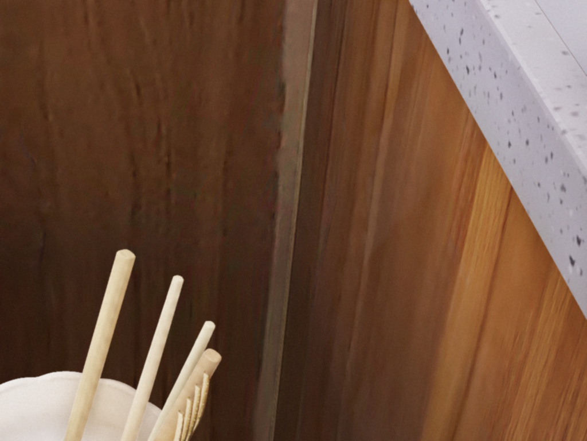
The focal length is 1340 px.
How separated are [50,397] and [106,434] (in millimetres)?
29

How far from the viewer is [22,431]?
1.793 feet

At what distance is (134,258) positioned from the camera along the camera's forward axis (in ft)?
1.657

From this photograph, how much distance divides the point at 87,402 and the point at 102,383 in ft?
0.040

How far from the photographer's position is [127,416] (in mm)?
539

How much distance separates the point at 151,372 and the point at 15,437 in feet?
0.247

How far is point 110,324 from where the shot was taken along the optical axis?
0.516 m

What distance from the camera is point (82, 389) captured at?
53.0cm

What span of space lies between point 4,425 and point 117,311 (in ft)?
0.232

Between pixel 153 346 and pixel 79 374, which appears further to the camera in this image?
pixel 79 374

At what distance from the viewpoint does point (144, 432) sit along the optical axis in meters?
0.534

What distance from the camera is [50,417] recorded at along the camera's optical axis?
546mm

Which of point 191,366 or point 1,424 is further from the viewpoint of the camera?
point 1,424

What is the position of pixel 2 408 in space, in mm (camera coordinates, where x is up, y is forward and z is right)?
(-75, 534, -116)

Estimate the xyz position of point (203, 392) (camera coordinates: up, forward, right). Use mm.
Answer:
(-59, 463, -31)

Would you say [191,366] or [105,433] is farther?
[105,433]

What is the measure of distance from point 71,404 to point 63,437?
0.073 ft

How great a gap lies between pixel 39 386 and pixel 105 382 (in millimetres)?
27

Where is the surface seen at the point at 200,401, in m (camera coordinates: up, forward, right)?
(-0.063, 0.466, -0.032)

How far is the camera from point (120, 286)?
20.00 inches

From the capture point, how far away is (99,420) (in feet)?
1.792
